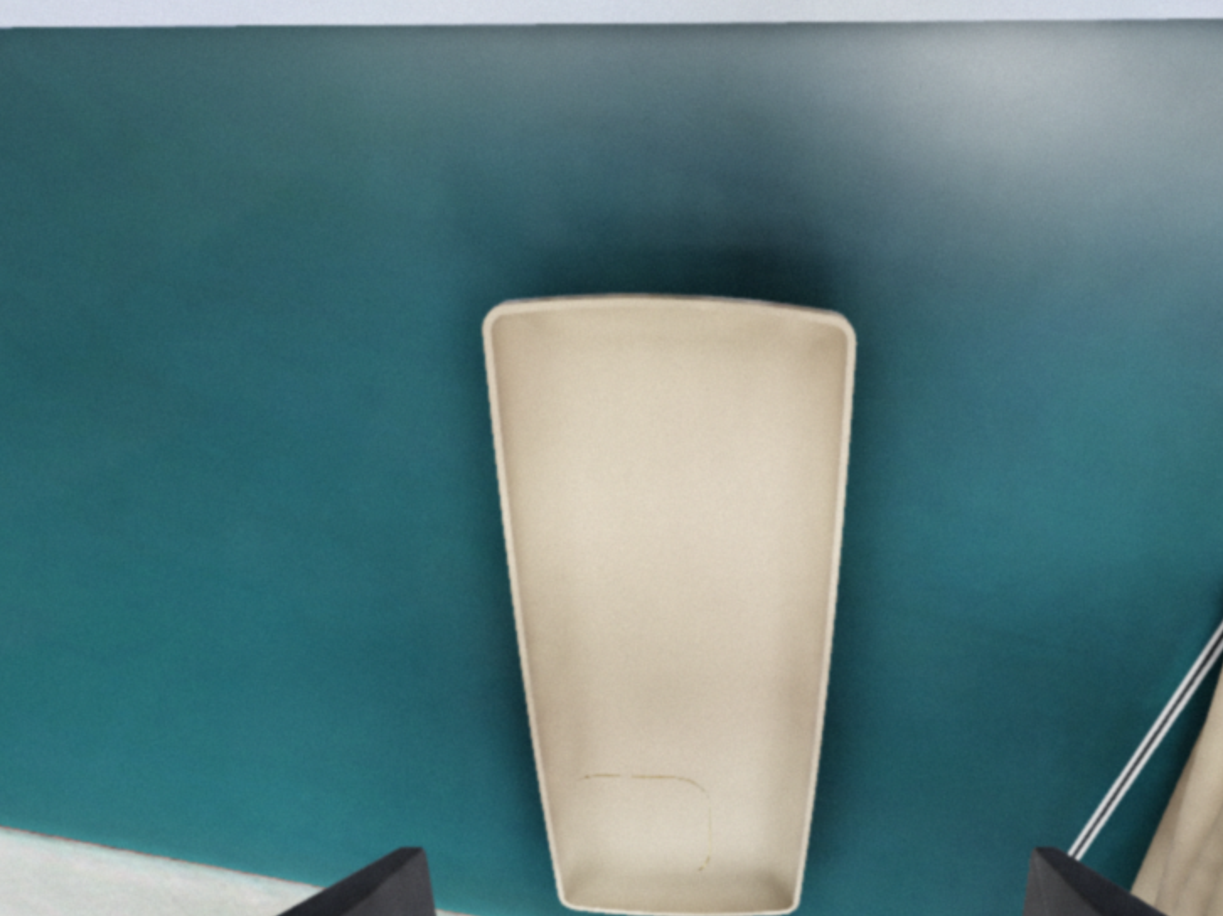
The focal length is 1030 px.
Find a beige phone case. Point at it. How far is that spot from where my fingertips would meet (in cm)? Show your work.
Where the fingertips would meet: pixel (729, 889), depth ≈ 12.5 cm
Beige phone case: pixel (708, 743), depth ≈ 20.7 cm
Forward = object depth - fingertip depth = 20.7 - 12.5 = 8.2 cm
Right of the fingertips ≈ -0.6 cm
Down from the fingertips ≈ -0.7 cm
Distance = √(forward² + right² + down²) = √(8.2² + (-0.6)² + (-0.7)²) = 8.3 cm
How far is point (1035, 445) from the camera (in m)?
0.171
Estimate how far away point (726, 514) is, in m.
0.176
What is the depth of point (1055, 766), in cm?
21.3
